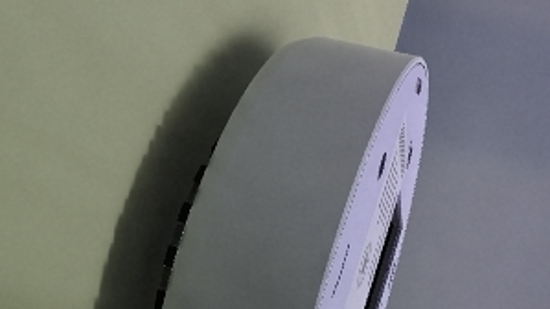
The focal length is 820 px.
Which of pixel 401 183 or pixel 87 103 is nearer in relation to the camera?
pixel 87 103

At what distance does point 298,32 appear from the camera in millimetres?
207

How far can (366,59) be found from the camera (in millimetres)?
151

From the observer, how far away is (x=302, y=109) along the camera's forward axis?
13.7cm

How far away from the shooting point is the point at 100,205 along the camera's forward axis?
4.95 inches

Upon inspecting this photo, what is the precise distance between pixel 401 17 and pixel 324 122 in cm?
22.5

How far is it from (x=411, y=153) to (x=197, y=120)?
57 millimetres

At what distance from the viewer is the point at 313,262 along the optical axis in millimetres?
124

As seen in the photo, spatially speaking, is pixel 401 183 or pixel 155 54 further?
pixel 401 183

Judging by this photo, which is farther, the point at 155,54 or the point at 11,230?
the point at 155,54

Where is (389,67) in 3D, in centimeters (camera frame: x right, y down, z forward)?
(2.1, -1.6, 14.9)

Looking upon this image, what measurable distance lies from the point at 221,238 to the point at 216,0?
0.047 m

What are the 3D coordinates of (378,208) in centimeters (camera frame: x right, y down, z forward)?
(2.0, 1.0, 15.7)

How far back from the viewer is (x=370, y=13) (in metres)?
0.285

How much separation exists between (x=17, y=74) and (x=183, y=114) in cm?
5.3

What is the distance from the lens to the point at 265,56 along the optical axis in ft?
0.610

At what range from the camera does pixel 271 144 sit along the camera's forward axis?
13.3cm

